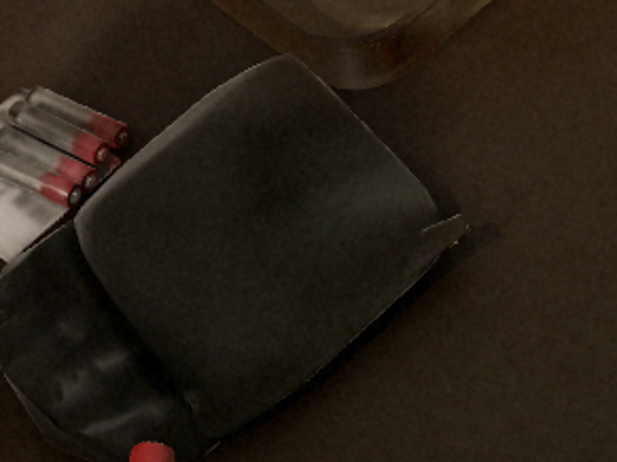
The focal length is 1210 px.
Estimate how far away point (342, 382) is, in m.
0.401
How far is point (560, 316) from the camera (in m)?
0.406
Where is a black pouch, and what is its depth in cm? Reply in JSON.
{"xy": [287, 215], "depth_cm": 40.7}
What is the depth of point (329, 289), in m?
0.397
